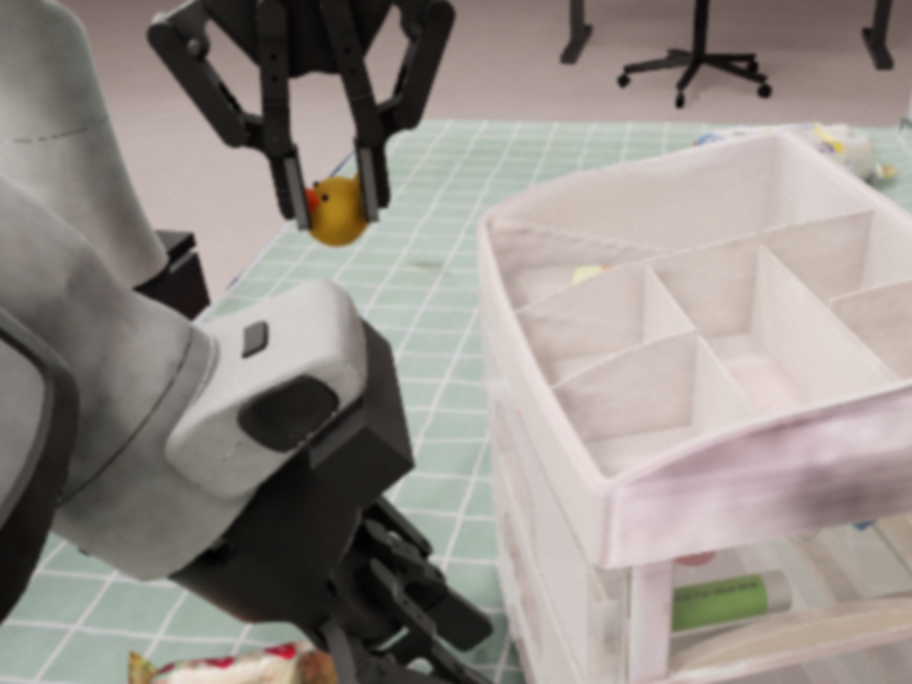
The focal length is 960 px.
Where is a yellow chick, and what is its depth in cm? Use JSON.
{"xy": [335, 215], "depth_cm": 46.5}
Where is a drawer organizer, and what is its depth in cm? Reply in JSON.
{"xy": [781, 385], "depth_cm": 37.4}
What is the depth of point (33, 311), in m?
0.286
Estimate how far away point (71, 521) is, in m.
0.317
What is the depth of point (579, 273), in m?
0.442
